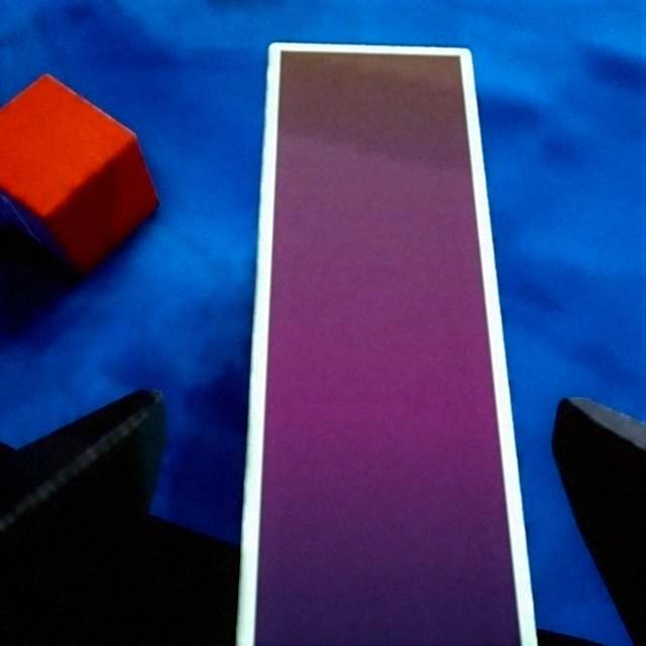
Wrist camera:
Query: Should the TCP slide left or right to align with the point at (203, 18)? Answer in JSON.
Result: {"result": "left"}
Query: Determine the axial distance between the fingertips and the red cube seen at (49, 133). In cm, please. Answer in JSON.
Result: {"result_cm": 5.8}
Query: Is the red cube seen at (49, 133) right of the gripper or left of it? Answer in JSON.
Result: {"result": "left"}
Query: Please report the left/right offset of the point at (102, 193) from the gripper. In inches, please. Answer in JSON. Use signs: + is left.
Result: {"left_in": 2.3}
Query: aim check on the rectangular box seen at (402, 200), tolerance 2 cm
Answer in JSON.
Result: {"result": false}
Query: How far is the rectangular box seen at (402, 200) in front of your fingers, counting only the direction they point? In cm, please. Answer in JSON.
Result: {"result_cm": 0.8}
